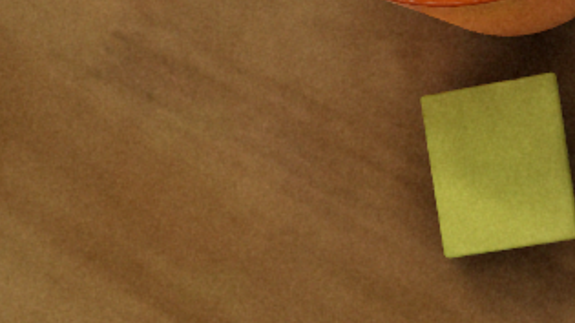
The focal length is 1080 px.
| the yellow block at (486,148) width (real) | 2.8 centimeters |
| camera depth of the yellow block at (486,148) | 22.1 centimeters |
